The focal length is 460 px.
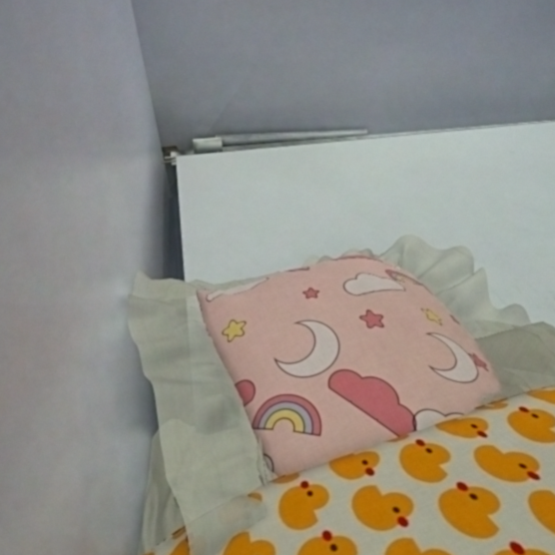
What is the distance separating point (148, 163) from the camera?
0.36 m

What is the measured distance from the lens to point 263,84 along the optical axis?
46.3cm

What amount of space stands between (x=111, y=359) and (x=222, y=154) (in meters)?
0.32

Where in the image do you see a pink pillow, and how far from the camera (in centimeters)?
[289, 369], 18.3 centimeters

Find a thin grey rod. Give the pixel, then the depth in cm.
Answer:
(269, 137), 48.7 cm

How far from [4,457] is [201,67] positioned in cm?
42.4

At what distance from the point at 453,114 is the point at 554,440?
17.66 inches

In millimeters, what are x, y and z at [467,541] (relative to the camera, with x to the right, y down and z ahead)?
(49, 68, 112)

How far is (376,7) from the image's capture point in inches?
17.28

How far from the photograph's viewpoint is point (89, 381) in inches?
5.53

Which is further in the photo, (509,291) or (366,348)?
(509,291)

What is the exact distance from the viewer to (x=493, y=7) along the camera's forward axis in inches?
17.94

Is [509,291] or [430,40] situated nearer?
[509,291]

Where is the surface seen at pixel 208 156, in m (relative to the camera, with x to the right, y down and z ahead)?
(-0.065, -0.112, 0.448)

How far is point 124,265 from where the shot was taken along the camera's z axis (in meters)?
0.22

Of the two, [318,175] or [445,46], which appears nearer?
[318,175]

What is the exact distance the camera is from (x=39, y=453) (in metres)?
0.10

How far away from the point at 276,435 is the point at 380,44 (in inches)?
16.32

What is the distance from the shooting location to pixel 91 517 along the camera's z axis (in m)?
0.12
